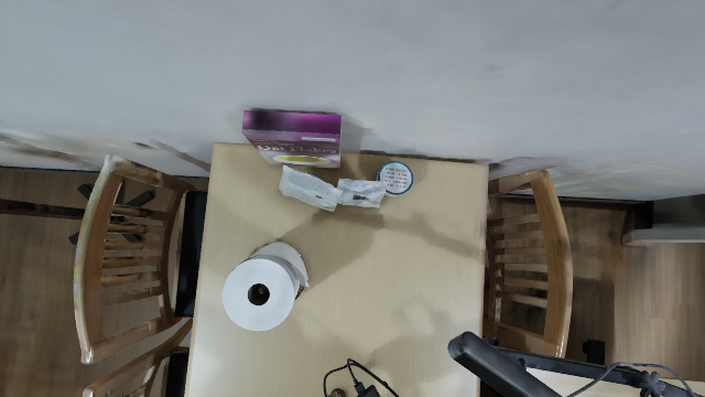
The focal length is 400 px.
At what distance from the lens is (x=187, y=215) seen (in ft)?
4.415

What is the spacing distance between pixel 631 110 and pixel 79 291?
119.7cm

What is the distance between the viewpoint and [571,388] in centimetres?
106.1

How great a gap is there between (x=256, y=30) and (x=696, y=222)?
1874 mm

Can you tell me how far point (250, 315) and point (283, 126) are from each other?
0.368m

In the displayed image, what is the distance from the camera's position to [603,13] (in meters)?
0.425

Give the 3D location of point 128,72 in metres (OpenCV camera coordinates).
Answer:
(-0.357, -0.201, 0.638)

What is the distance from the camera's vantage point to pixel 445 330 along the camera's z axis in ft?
3.485

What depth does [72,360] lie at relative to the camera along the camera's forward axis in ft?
5.627

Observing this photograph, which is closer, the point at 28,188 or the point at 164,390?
the point at 164,390

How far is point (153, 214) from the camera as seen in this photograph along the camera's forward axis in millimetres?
1190

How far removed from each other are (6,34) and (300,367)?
88.4 cm

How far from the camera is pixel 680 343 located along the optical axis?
187.0 cm

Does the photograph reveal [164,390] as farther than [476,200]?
Yes

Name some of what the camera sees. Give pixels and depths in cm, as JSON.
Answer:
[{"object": "white paper towel roll", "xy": [275, 282], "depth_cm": 77.2}, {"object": "white packet", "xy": [368, 192], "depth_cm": 96.7}, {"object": "purple cereal box", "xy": [288, 131], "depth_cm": 77.2}, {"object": "wooden chair", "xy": [195, 208], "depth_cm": 134.9}]

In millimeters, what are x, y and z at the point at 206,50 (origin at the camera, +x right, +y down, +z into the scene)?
(-200, -203, 550)

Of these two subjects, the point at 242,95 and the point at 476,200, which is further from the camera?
the point at 476,200

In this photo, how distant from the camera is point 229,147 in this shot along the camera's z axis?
1.082 meters
